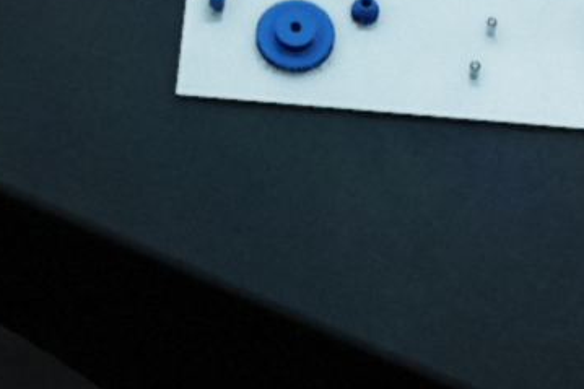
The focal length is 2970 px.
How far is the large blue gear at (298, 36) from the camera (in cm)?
233.1
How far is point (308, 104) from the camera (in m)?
2.313
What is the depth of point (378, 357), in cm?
222.1
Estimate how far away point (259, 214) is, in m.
2.273
